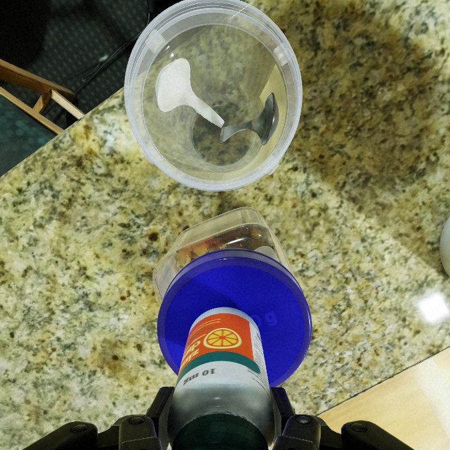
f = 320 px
Q1. Q: lateral offset of the metal spoon near (267, 121) from the end effector's fingertips.
A1. Right: 0.032 m

Q2. Determine if the end effector, advanced 0.039 m along its pointing direction, would still be short of the metal spoon near (267, 121). Answer yes or no.
A2. Yes

Q3. How much do I need to move up or down, in my own frame, to center the gripper on the metal spoon near (267, 121)?
A3. Up: 0.183 m

